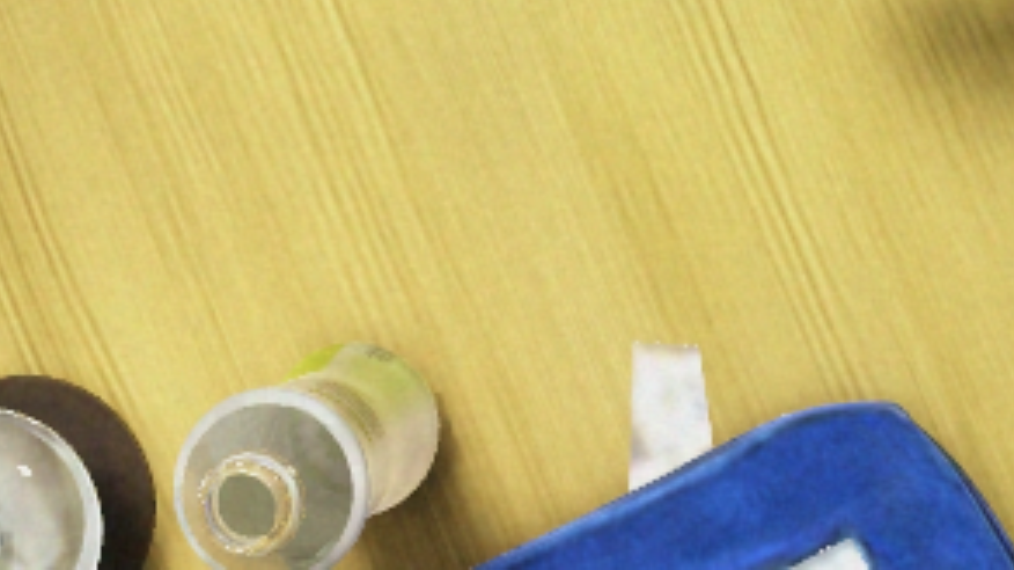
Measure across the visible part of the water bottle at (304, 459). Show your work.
Actual size ≈ 5.6 cm
Opposite edges: (267, 389), (351, 545)
Size in pixels = sqrt((351 - 267)^2 + (545 - 389)^2) = 177 px
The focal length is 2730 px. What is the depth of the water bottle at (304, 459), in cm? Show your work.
Depth = focal length * actual size / size in pixels = 2730 * 5.6 / 177 = 86.4 cm
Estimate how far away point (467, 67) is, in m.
1.040
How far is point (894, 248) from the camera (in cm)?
102.4
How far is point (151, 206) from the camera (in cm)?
104.6
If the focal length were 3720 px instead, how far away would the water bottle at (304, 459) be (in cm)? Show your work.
Depth = focal length * actual size / size in pixels = 3720 * 5.6 / 177 = 117.7 cm
